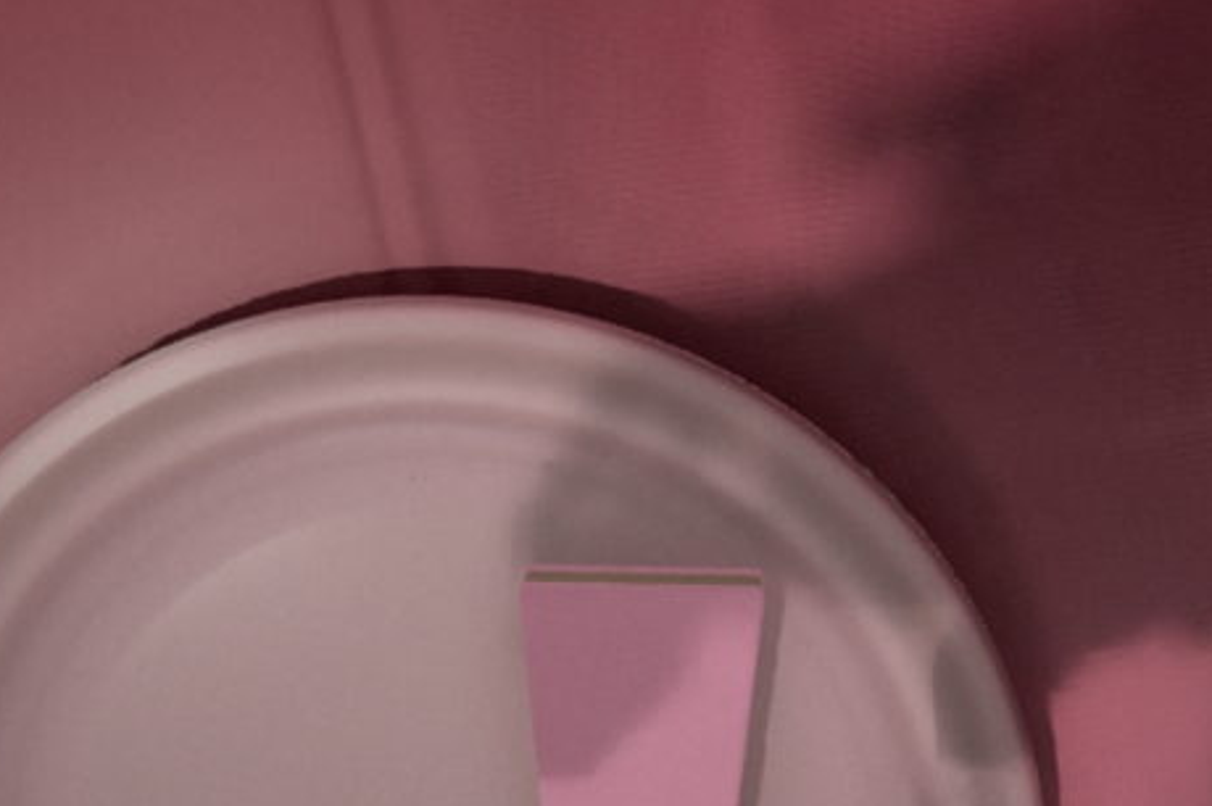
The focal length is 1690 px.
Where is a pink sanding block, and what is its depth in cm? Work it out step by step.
Position in the image: (670, 744)
Edge pixels: (540, 804), (737, 804)
Apparent size = 737 - 540 = 197 px
True size ≈ 2.5 cm
Depth = focal length * true size / apparent size = 1690 * 2.5 / 197 = 21.4 cm
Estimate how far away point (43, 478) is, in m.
0.21
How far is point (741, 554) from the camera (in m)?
0.21
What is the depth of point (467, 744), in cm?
22.1
